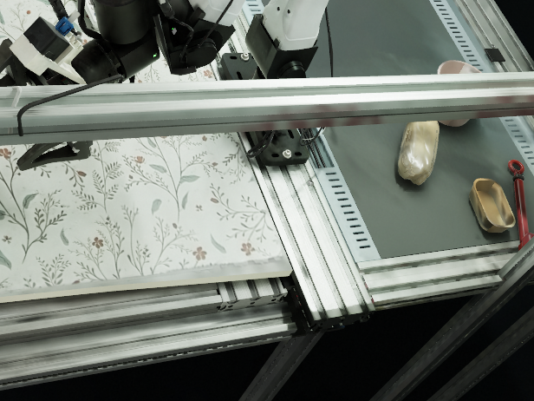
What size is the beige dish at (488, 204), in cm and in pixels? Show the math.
True size ≈ 8.5 cm
Edge pixels: (479, 178), (501, 231)
Apparent size = sqrt((501 - 479)^2 + (231 - 178)^2) = 57 px
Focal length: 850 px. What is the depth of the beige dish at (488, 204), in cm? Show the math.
Depth = focal length * true size / apparent size = 850 * 8.5 / 57 = 126.8 cm
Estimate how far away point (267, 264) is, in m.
1.05
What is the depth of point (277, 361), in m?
1.22
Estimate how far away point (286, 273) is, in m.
1.07
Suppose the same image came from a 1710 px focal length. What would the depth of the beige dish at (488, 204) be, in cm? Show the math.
Depth = focal length * true size / apparent size = 1710 * 8.5 / 57 = 255.0 cm
